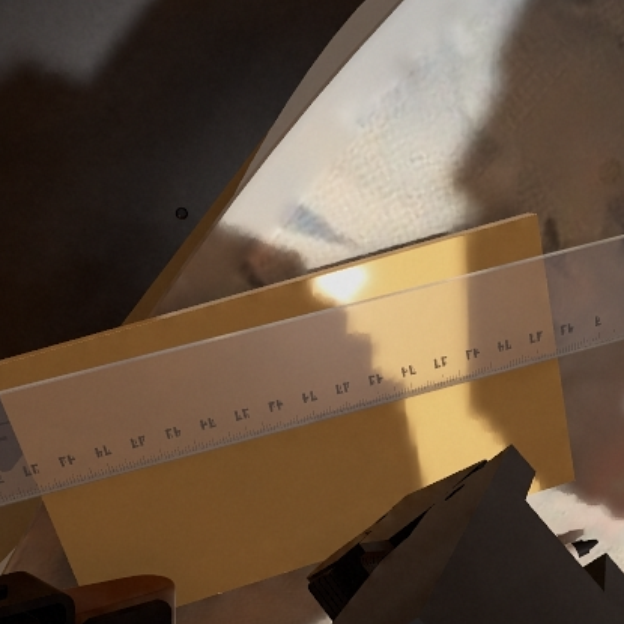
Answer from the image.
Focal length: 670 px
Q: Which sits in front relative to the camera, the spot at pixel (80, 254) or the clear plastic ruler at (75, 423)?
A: the clear plastic ruler at (75, 423)
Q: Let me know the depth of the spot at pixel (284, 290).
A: 17.1 cm
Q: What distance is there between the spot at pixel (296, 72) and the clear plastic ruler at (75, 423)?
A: 41.8 cm
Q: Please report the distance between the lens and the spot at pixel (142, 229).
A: 53.1 cm
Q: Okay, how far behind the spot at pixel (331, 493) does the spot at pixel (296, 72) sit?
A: 33.7 cm
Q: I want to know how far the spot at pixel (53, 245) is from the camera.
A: 52.3 cm
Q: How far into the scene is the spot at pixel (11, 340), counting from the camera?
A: 53.4 cm
